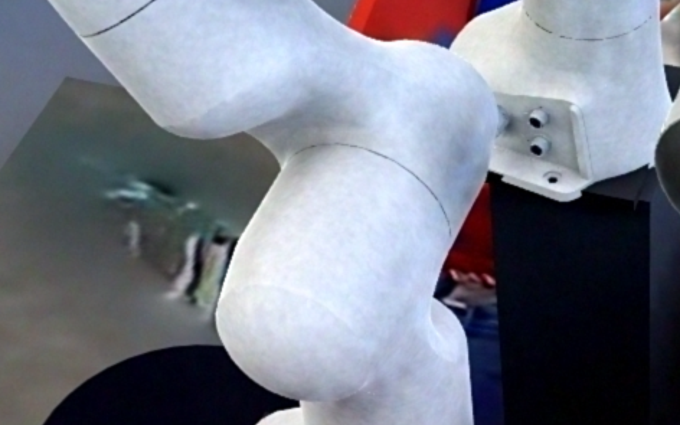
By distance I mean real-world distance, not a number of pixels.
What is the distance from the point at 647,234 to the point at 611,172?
0.213 feet

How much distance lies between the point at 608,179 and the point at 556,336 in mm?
208

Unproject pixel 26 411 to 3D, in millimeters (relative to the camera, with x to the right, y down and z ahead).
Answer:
(-382, 243, 2633)

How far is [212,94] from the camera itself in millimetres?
1166

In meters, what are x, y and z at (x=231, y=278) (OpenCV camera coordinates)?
(-0.060, 0.037, 1.193)

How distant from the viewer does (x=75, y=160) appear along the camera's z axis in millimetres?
2952

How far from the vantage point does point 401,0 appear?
2254 mm

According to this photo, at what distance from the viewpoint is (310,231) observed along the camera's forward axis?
118.1 cm

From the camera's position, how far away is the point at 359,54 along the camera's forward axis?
1213 millimetres

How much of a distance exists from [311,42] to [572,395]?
827 mm

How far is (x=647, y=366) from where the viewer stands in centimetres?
187.1

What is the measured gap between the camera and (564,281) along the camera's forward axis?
1.835 m

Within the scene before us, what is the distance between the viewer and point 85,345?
2703 millimetres

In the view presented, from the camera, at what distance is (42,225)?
286.6 cm

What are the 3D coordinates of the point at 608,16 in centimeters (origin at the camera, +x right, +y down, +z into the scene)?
(20.7, -15.1, 163.8)

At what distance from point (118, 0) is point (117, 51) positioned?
0.034 metres
